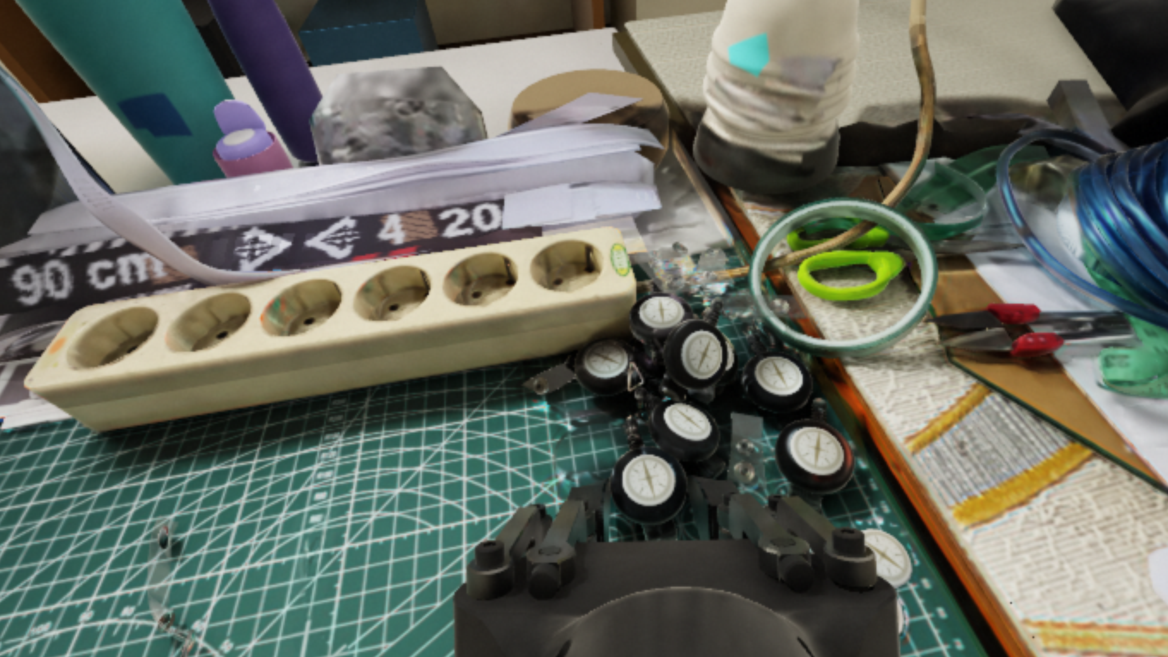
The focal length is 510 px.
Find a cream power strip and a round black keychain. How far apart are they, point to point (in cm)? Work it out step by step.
Cream power strip: pixel (323, 337), depth ≈ 24.1 cm
Round black keychain: pixel (642, 486), depth ≈ 21.0 cm
Offset in the image plane ≈ 16.0 cm
Depth offset = 24.1 - 21.0 = 3.1 cm
Distance = sqrt(offset in the image plane^2 + depth offset^2) = sqrt(16.0^2 + 3.1^2) = 16.3 cm
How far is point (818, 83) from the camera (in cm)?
27.0
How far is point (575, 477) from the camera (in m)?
0.232
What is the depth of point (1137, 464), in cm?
20.4
